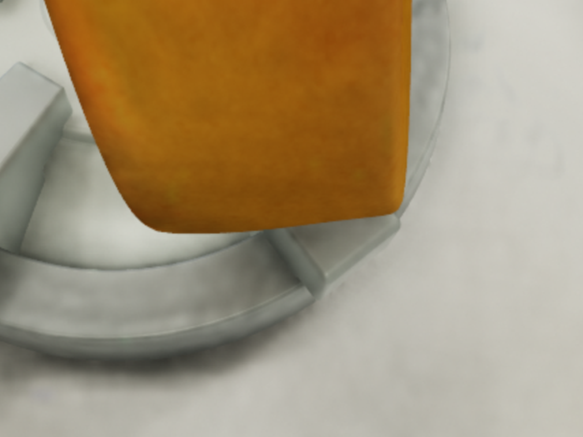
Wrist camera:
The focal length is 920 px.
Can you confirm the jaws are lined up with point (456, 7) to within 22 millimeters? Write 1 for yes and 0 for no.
0
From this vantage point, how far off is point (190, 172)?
Approx. 99 millimeters.
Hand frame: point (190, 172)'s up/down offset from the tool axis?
11 millimeters up.
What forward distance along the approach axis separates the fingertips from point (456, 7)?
Approx. 142 millimeters.
